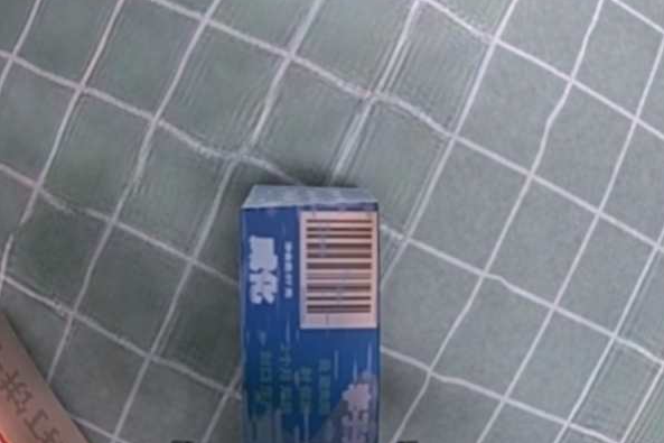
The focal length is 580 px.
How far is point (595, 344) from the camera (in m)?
0.240
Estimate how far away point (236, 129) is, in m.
0.229
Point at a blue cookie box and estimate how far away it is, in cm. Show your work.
Location: (302, 288)
Endpoints: (242, 376), (379, 376)
Span in pixels = 379 - 242 = 137 px
Actual span ≈ 4.6 cm
Depth = focal length * actual span / span in pixels = 580 * 4.6 / 137 = 19.5 cm
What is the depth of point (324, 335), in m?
0.185
